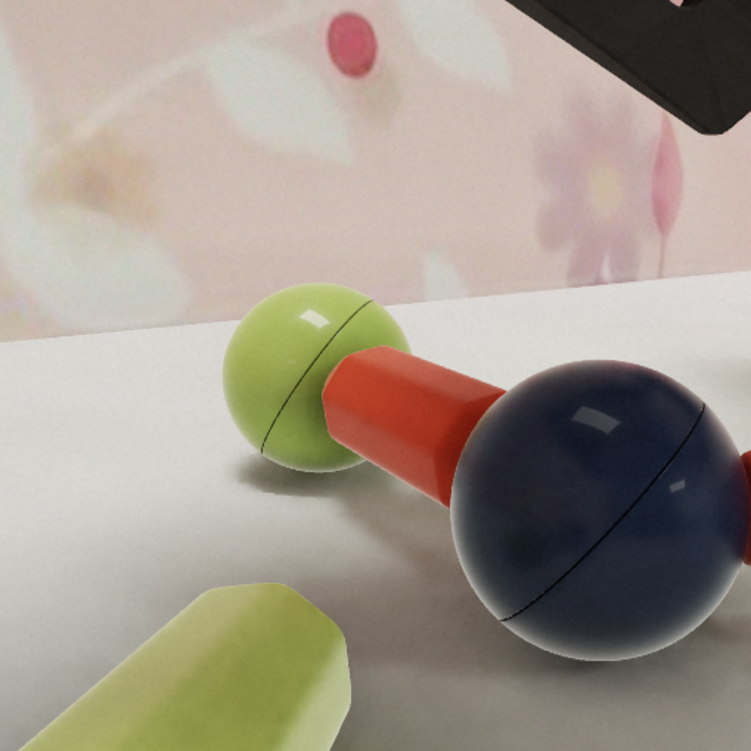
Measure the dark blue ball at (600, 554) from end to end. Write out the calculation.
Real span ≈ 3.3 cm
Endpoints: (600, 360), (600, 660)
Span in the image = 660 - 360 = 300 px
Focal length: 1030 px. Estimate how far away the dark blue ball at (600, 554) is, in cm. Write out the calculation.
Depth = focal length · real span / span in the image = 1030 · 3.3 / 300 = 11.3 cm
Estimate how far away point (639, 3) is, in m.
0.120
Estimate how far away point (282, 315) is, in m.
0.176
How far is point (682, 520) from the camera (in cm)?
10.5
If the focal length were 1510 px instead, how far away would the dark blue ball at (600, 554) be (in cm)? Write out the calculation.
Depth = focal length · real span / span in the image = 1510 · 3.3 / 300 = 16.6 cm
